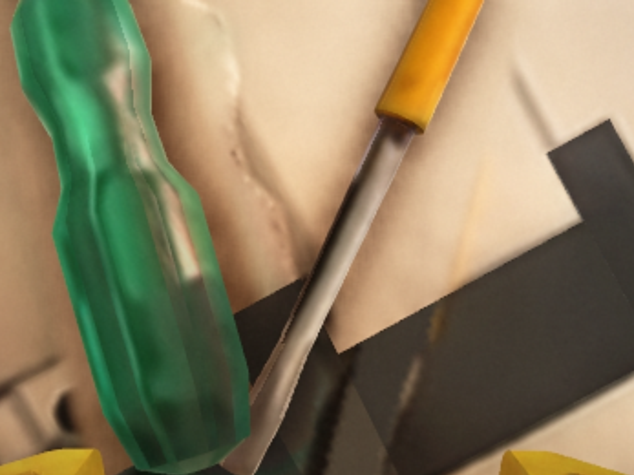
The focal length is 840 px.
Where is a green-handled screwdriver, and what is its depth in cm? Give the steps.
Location: (174, 309)
Opposite edges: (57, 250), (202, 209)
Size in pixels = sqrt((202 - 57)^2 + (250 - 209)^2) = 151 px
Actual size: about 2.5 cm
Depth = focal length * actual size / size in pixels = 840 * 2.5 / 151 = 13.9 cm
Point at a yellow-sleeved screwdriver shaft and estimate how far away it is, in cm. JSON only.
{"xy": [435, 24], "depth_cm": 14.8}
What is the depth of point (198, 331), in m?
0.14
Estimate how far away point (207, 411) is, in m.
0.13
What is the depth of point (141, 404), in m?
0.13
